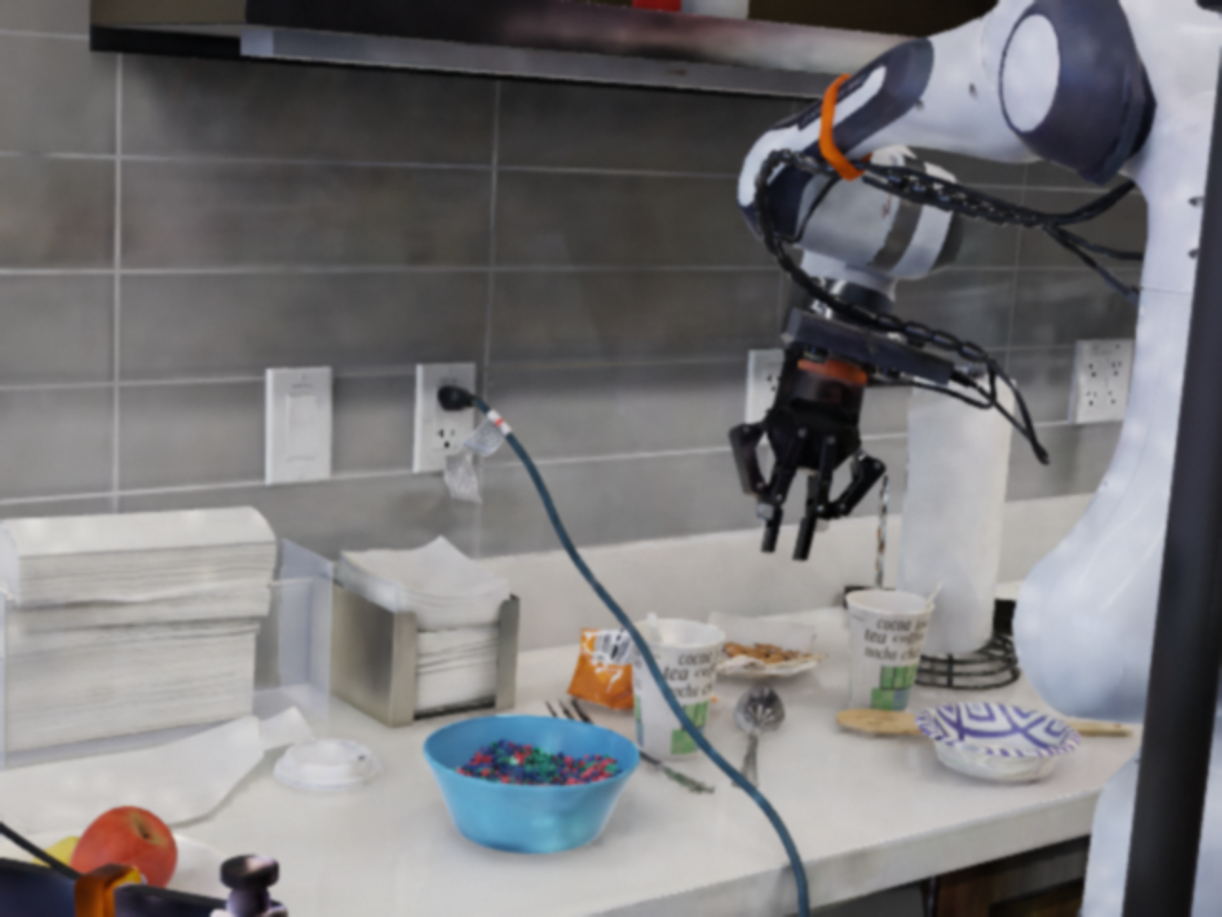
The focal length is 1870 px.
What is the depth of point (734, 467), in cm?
217.9
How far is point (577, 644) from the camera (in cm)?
206.2
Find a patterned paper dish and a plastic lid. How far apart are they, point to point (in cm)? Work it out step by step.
Patterned paper dish: at (1012, 738), depth ~ 179.4 cm
Plastic lid: at (300, 772), depth ~ 159.0 cm
Offset across the image ~ 64.8 cm
Depth offset = 179.4 - 159.0 = 20.4 cm
Total distance = sqrt(offset across the image**2 + depth offset**2) = sqrt(64.8**2 + 20.4**2) = 67.9 cm
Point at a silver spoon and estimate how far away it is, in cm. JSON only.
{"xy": [764, 694], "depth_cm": 184.3}
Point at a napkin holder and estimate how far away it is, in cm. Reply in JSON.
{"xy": [369, 667], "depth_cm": 177.2}
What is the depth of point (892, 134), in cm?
133.9
